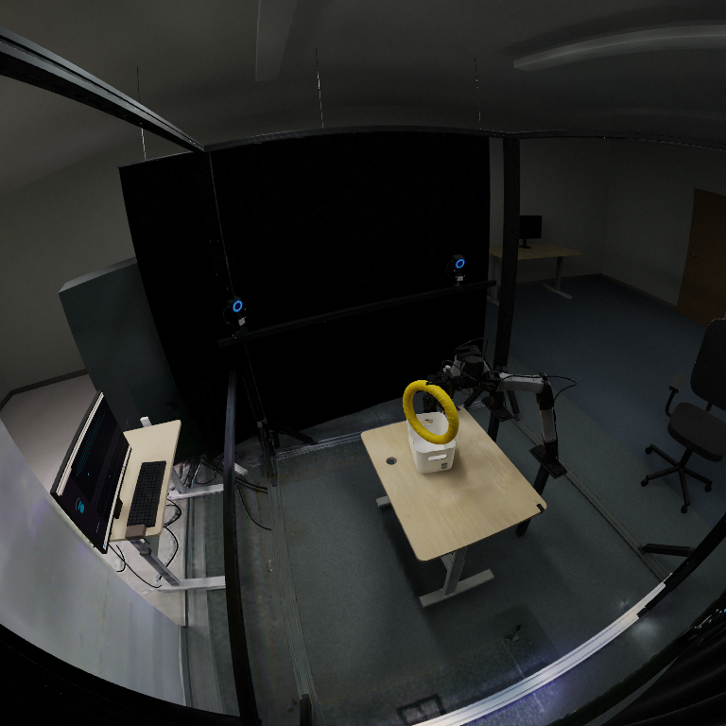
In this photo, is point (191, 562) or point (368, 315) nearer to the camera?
point (191, 562)

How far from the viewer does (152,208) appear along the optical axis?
169.3cm

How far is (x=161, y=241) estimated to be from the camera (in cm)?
180.8

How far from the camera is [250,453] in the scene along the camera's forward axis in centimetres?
259.2

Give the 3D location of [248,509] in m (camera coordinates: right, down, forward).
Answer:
(-0.749, 0.959, 2.111)

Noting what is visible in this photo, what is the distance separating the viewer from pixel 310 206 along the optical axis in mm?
2092

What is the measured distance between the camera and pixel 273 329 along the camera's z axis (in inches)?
81.86

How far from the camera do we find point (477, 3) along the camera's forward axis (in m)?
1.023

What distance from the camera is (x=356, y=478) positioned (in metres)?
2.315

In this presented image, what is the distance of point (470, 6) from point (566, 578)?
9.848 ft

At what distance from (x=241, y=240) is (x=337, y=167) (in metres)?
0.755

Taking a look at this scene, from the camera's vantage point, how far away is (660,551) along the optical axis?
4.225 ft

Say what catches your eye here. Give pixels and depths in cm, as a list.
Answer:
- yellow ring (414, 423): 147.5 cm

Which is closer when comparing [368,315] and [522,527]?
[522,527]

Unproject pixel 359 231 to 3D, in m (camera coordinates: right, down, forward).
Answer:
(-0.022, -0.889, 2.293)

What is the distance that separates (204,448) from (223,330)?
904mm

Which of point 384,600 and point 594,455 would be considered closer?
point 384,600

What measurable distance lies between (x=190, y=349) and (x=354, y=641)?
78.06 inches
